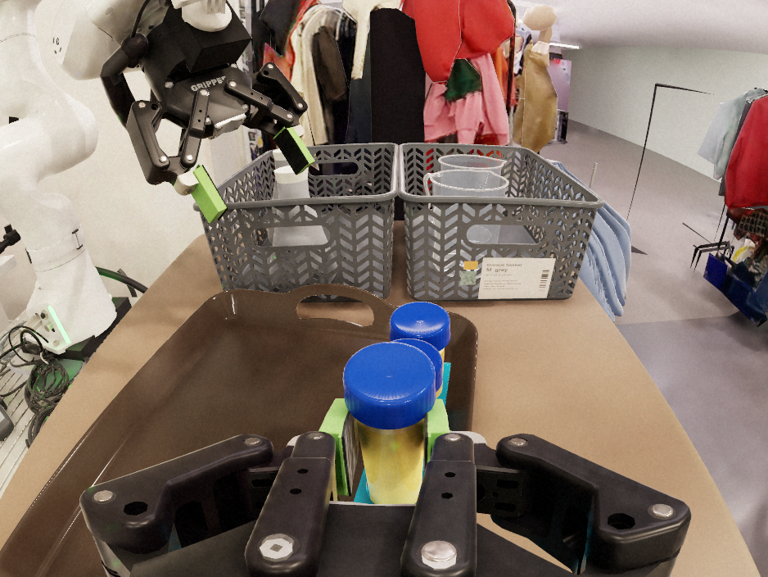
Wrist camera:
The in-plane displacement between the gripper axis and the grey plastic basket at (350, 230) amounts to 5.2 cm to the left and 10.7 cm up.
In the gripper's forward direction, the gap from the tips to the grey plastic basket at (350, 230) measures 24.3 cm.
